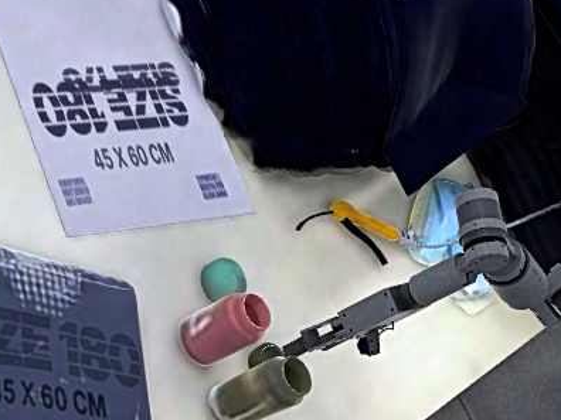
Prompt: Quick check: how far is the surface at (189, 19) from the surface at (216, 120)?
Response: Approx. 17 cm

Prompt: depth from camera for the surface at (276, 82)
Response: Approx. 290 cm

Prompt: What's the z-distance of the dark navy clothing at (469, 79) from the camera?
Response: Approx. 320 cm

